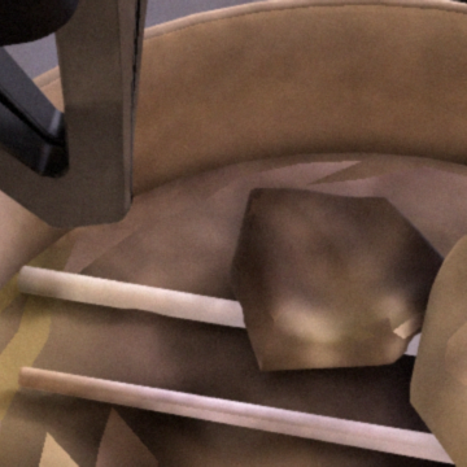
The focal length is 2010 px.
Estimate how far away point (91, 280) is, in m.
0.44
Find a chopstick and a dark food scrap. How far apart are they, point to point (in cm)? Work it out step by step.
Chopstick: at (164, 404), depth: about 41.9 cm
Dark food scrap: at (321, 271), depth: about 43.3 cm
Offset in the image plane: about 4.4 cm
Depth offset = 43.3 - 41.9 = 1.4 cm
Straight-line distance = sqrt(offset in the image plane^2 + depth offset^2) = sqrt(4.4^2 + 1.4^2) = 4.6 cm
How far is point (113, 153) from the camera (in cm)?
33.1
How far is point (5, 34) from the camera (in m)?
0.26
